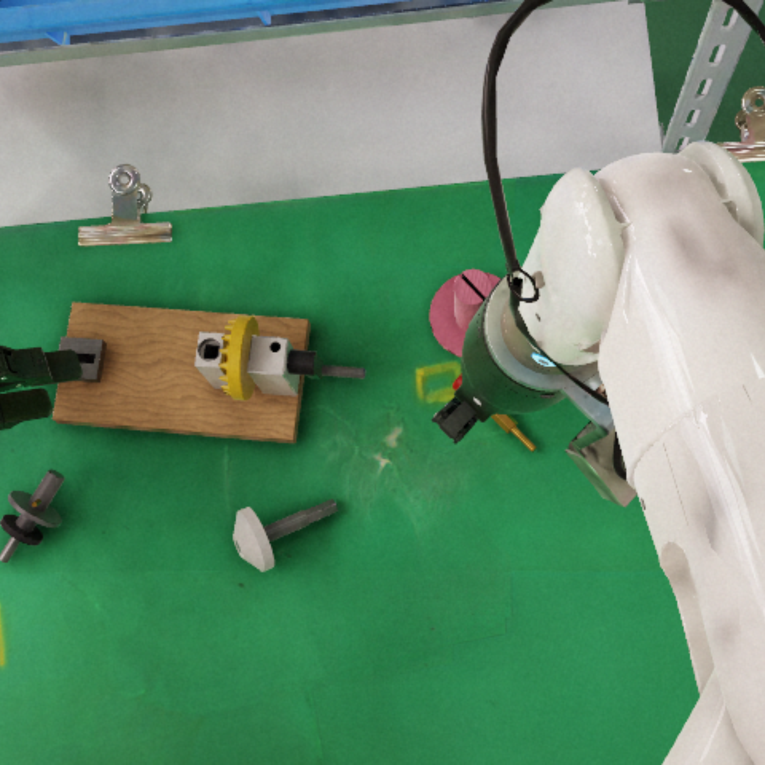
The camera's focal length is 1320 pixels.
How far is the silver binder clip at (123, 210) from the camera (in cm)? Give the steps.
Physical size ≈ 6.5 cm
Opposite edges: (121, 164), (125, 243)
Apparent size = √((125 − 121)² + (243 − 164)²) = 79 px
Distance = focal length × physical size / apparent size = 1320 × 6.5 / 79 = 108.6 cm
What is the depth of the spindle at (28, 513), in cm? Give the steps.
Physical size ≈ 4.1 cm
Opposite edges: (16, 491), (42, 538)
Apparent size = √((42 − 16)² + (538 − 491)²) = 54 px
Distance = focal length × physical size / apparent size = 1320 × 4.1 / 54 = 100.2 cm
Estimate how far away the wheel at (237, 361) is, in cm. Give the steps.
Physical size ≈ 6.1 cm
Opposite edges: (234, 399), (242, 315)
Apparent size = √((242 − 234)² + (399 − 315)²) = 84 px
Distance = focal length × physical size / apparent size = 1320 × 6.1 / 84 = 95.9 cm
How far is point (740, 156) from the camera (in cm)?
102.6
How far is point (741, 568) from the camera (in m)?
0.42
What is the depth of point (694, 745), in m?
0.42
